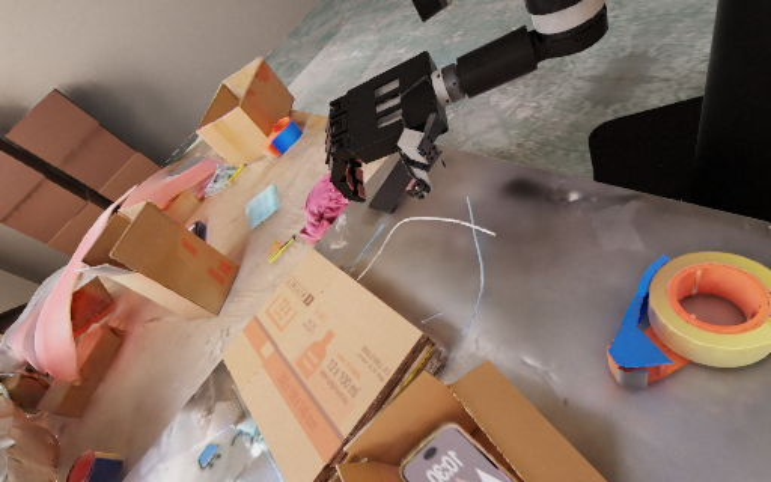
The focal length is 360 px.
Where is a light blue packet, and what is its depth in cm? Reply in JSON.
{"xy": [268, 195], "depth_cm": 116.7}
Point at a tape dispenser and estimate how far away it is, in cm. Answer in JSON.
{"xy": [645, 357], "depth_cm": 37.5}
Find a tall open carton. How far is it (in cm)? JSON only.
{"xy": [191, 268], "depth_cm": 91.1}
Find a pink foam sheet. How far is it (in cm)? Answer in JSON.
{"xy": [54, 336], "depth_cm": 102.5}
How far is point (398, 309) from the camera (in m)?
0.64
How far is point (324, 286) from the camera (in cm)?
62.0
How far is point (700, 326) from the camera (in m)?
0.37
